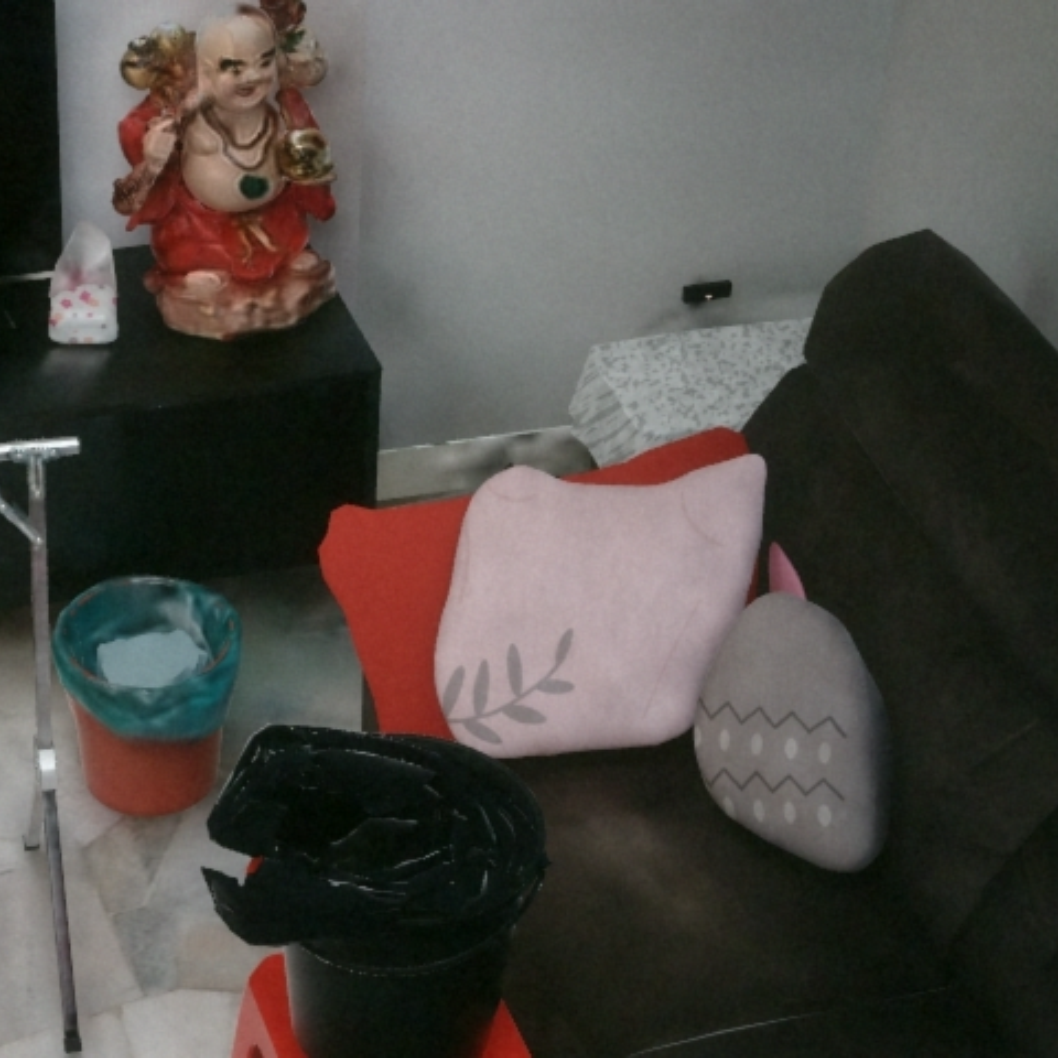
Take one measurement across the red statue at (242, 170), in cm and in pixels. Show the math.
Actual size: about 29.7 cm
Opposite edges: (132, 170), (330, 170)
Size in pixels = 330 - 132 = 198 px
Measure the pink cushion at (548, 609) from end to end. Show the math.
Actual size: about 38.9 cm
Opposite edges: (440, 615), (746, 600)
Size in pixels = sqrt((746 - 440)^2 + (615 - 600)^2) = 306 px
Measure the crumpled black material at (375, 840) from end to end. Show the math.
Actual size: about 37.0 cm
Opposite edges: (207, 831), (546, 851)
Size in pixels = sqrt((546 - 207)^2 + (851 - 831)^2) = 340 px
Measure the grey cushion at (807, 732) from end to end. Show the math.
Actual size: about 26.3 cm
Opposite edges: (756, 835), (852, 642)
Size in pixels = sqrt((852 - 756)^2 + (835 - 642)^2) = 216 px
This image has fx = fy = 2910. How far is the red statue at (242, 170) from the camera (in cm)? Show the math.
Distance = focal length * actual size / size in pixels = 2910 * 29.7 / 198 = 436.5 cm
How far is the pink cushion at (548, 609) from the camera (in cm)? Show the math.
Distance = focal length * actual size / size in pixels = 2910 * 38.9 / 306 = 369.9 cm
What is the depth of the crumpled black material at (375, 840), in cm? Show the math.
Distance = focal length * actual size / size in pixels = 2910 * 37.0 / 340 = 316.7 cm
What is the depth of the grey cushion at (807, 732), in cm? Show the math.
Distance = focal length * actual size / size in pixels = 2910 * 26.3 / 216 = 354.3 cm
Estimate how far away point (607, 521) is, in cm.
373.7
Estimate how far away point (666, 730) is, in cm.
364.7
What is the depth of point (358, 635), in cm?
378.7
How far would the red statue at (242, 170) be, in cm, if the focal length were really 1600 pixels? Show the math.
Distance = focal length * actual size / size in pixels = 1600 * 29.7 / 198 = 240.0 cm
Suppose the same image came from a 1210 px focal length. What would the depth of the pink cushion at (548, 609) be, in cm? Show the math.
Distance = focal length * actual size / size in pixels = 1210 * 38.9 / 306 = 153.8 cm
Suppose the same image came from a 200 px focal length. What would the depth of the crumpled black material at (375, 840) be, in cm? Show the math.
Distance = focal length * actual size / size in pixels = 200 * 37.0 / 340 = 21.8 cm
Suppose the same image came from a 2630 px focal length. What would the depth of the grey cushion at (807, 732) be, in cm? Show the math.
Distance = focal length * actual size / size in pixels = 2630 * 26.3 / 216 = 320.2 cm
